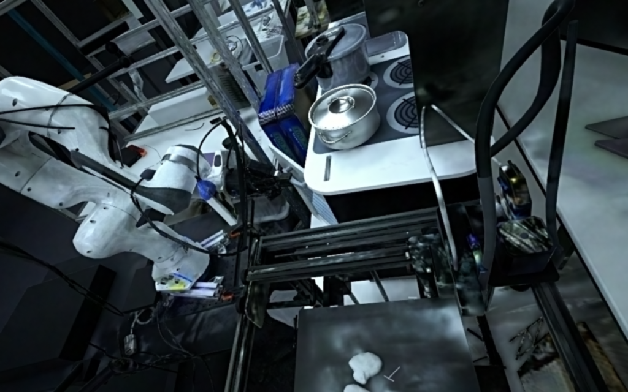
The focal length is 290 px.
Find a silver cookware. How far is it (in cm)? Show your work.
Position in the image: (352, 109)
Endpoints: (310, 122), (374, 90)
Size in the image = √((374 - 310)² + (122 - 90)²) = 72 px
True size ≈ 12.0 cm
Distance from the camera = focal length · true size / size in the image = 290 · 12.0 / 72 = 48.3 cm
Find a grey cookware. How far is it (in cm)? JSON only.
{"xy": [354, 37], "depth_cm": 55.9}
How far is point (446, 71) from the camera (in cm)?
35.4
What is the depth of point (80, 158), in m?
0.620
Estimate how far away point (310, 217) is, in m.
2.274
